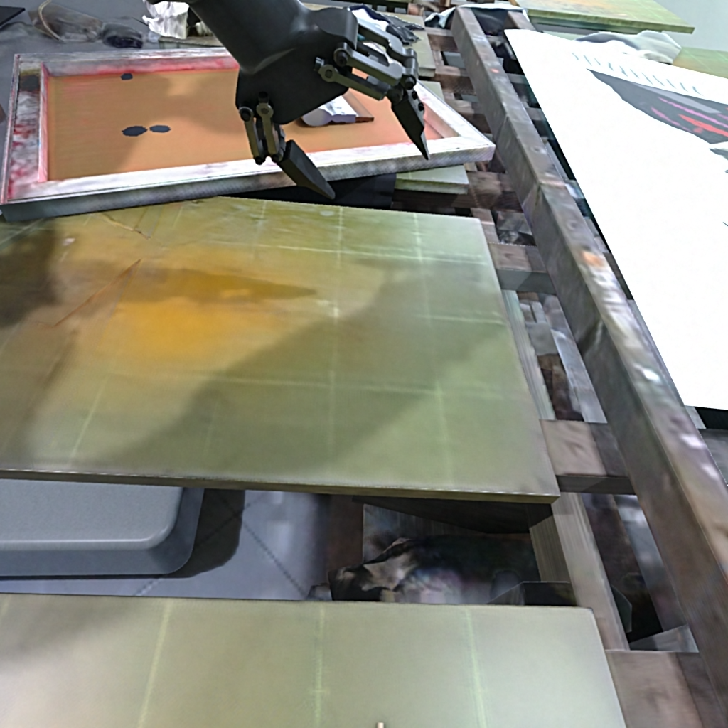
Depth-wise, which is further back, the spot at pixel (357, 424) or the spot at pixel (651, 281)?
spot at pixel (651, 281)
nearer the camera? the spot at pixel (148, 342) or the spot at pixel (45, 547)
spot at pixel (148, 342)
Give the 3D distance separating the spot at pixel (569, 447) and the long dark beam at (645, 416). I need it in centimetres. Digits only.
7.0
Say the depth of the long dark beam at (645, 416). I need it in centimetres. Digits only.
39.8
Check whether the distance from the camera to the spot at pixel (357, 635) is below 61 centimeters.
yes
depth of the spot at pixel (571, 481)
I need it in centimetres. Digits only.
42.3
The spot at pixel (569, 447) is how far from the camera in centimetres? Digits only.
43.2
